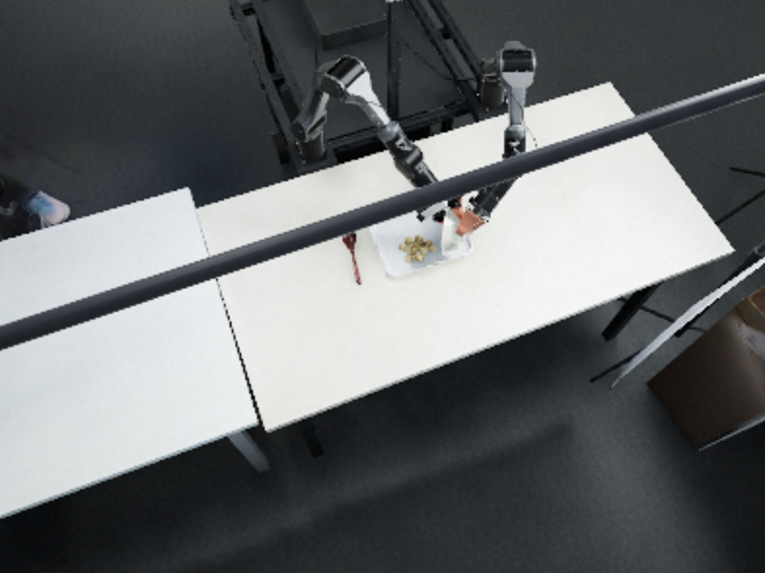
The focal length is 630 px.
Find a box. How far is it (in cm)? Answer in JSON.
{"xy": [349, 12], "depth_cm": 212.4}
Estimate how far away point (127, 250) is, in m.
1.747
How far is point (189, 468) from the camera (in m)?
2.214
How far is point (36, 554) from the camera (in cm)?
207.5
